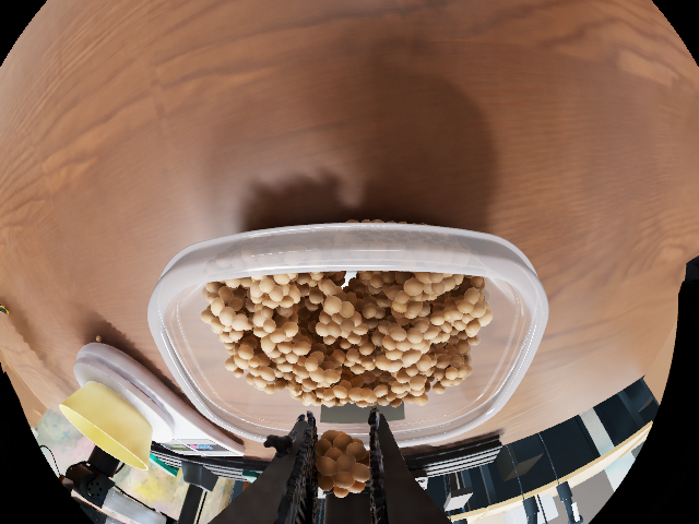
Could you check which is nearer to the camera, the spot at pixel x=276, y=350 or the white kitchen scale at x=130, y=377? the spot at pixel x=276, y=350
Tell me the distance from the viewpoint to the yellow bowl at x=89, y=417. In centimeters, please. 14.0 cm
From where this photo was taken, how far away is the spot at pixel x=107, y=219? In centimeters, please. 14.4 cm
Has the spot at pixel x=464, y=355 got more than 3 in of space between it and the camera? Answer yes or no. yes
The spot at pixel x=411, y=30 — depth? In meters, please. 0.100 m
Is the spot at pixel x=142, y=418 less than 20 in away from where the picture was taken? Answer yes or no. yes
